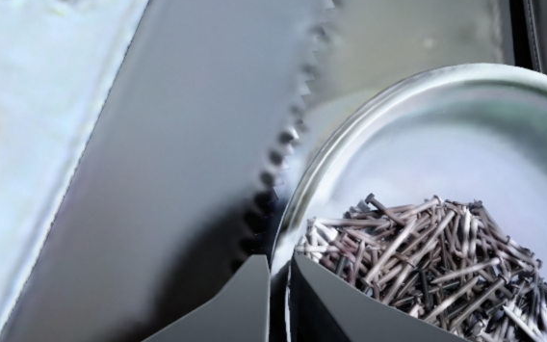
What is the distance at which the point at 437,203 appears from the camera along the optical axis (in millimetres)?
149

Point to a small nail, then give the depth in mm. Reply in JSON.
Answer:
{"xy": [403, 235], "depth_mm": 143}

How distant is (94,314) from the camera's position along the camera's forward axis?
168 mm

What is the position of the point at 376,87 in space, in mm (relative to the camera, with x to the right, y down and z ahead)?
(35, -29, 219)

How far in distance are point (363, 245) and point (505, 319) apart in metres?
0.040

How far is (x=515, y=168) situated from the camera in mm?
158

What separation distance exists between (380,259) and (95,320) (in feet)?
0.259

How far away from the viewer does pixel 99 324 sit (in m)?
0.168

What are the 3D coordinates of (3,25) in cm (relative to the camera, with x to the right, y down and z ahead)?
(-7.3, -4.0, 16.7)

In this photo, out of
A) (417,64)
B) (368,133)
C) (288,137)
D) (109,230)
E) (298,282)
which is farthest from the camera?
(417,64)

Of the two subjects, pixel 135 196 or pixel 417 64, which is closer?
pixel 135 196

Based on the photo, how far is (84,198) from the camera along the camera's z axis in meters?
0.168

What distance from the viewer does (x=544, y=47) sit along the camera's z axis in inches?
9.23

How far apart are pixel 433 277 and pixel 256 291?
0.240 feet

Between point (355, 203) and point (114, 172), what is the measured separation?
68mm

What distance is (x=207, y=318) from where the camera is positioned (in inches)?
2.84

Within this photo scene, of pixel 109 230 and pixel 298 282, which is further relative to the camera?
pixel 109 230

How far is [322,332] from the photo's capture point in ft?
0.263
